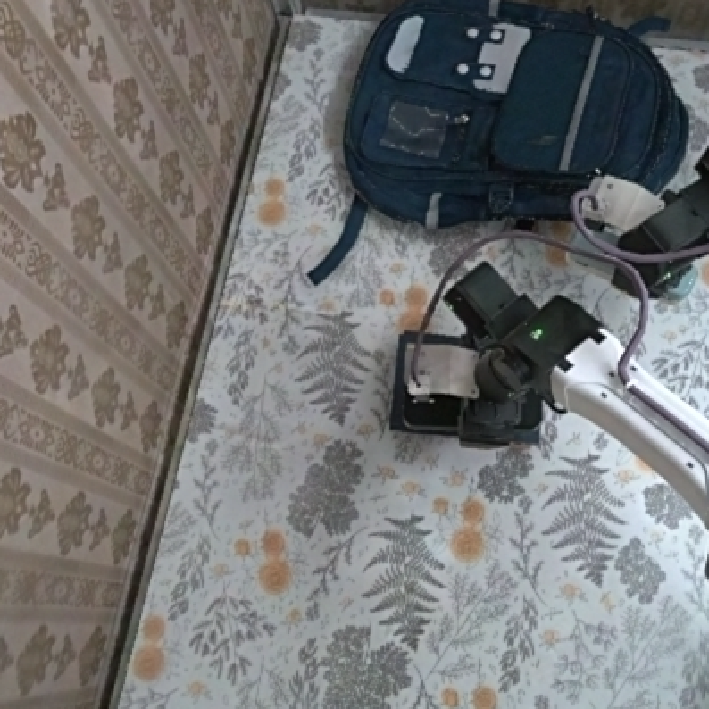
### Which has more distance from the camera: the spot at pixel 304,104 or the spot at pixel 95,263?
The spot at pixel 304,104.

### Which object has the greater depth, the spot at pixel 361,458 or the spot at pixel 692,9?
The spot at pixel 692,9.

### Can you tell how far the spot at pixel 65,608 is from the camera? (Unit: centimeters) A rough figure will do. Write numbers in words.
Eighty-five centimetres.

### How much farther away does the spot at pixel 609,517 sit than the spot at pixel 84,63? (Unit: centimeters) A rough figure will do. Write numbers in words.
Eighteen centimetres.

